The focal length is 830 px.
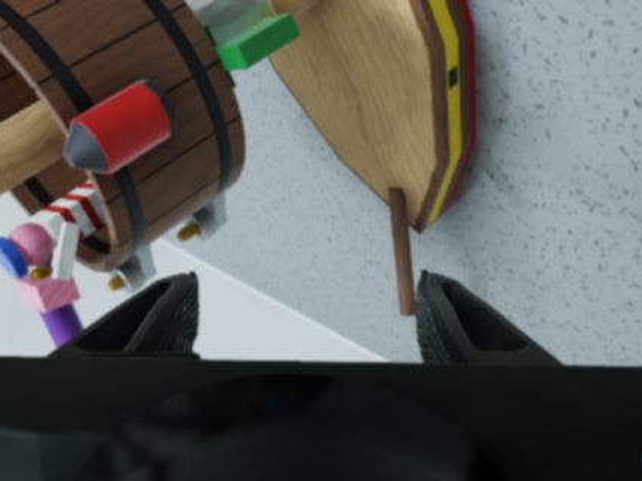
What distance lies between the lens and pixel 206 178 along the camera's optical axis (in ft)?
0.92

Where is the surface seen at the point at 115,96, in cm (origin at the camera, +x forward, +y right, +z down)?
(23.5, -5.8, -4.1)

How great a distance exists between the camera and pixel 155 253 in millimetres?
722

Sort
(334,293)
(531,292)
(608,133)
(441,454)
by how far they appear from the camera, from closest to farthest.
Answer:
(441,454), (608,133), (531,292), (334,293)

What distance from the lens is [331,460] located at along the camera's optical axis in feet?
0.27

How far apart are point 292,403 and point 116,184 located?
0.575 ft

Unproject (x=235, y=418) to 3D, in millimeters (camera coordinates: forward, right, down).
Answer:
(89, -9, 19)

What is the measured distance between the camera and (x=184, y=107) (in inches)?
10.26

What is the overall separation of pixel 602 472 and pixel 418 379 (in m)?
0.03

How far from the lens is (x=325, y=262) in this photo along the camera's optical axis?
54.0cm

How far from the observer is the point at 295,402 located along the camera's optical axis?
0.296 ft

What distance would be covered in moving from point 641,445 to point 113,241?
20.0cm

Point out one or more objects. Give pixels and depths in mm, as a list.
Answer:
- green block (260, 36): 261 mm

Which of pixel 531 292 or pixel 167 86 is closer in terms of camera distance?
pixel 167 86

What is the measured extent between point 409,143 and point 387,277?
14.7cm

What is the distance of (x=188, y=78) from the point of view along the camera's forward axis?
260 mm

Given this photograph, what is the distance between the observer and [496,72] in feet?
1.11

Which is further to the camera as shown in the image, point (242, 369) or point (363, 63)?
point (363, 63)
